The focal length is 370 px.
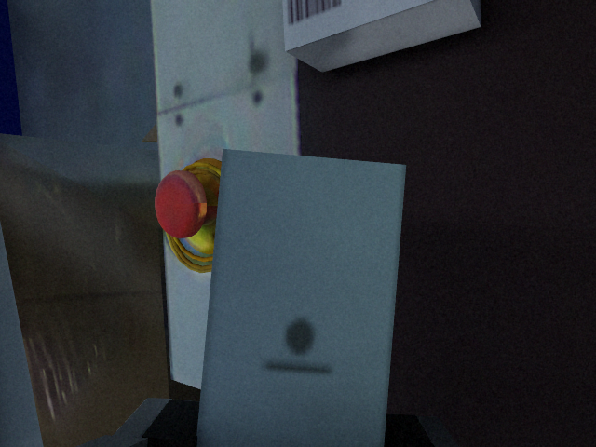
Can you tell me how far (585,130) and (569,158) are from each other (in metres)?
0.01

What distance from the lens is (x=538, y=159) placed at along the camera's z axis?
0.15m

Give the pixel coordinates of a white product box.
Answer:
(289, 348)

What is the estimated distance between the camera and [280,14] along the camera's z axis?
217 millimetres

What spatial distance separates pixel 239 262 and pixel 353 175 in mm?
26

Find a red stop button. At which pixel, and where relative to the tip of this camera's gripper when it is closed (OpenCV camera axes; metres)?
(174,190), offset (-0.075, -0.069, 0.149)

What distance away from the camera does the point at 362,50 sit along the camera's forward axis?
0.17m

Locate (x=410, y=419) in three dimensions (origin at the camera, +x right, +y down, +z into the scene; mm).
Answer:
(24, 41, 77)

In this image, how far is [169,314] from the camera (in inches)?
11.51

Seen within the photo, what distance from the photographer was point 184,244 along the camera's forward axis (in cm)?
27.7

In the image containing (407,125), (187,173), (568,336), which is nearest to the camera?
(568,336)

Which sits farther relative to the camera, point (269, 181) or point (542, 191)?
point (542, 191)

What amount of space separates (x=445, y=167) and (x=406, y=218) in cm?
3.0

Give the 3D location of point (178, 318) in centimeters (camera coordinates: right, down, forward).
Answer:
(-9.2, 7.3, 28.6)

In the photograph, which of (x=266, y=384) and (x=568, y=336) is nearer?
(x=266, y=384)

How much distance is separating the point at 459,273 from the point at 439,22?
10.8cm

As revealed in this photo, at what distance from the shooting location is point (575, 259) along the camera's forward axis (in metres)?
0.14

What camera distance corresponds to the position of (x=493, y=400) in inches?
6.33

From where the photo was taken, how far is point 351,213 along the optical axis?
0.07 metres
